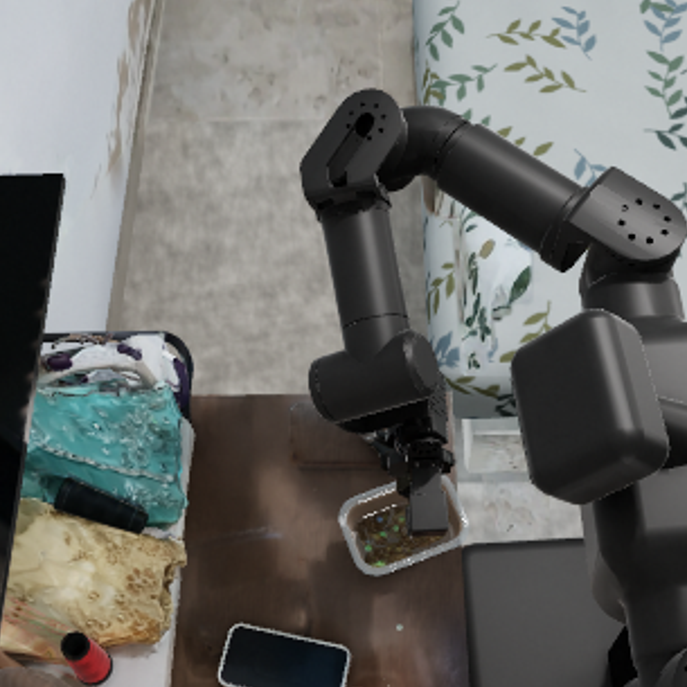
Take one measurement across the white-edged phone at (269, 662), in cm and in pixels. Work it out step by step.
Actual size ≈ 16.1 cm
Opposite edges: (223, 652), (346, 680)
Size in pixels = √((346 - 223)² + (680 - 652)²) = 126 px
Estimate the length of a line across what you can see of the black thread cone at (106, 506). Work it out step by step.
Actual size ≈ 11.7 cm
Opposite edges: (58, 493), (148, 519)
Size in pixels = √((148 - 58)² + (519 - 493)²) = 94 px
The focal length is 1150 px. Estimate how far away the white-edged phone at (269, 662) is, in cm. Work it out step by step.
Distance = focal length × actual size / size in pixels = 1150 × 16.1 / 126 = 146.9 cm
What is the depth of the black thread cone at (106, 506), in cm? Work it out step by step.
Distance = focal length × actual size / size in pixels = 1150 × 11.7 / 94 = 143.1 cm
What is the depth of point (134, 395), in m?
1.543
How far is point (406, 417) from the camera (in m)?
1.259
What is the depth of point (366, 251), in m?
1.221
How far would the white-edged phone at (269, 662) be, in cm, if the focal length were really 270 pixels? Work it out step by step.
Distance = focal length × actual size / size in pixels = 270 × 16.1 / 126 = 34.5 cm
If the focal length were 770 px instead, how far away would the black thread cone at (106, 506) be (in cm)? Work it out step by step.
Distance = focal length × actual size / size in pixels = 770 × 11.7 / 94 = 95.8 cm
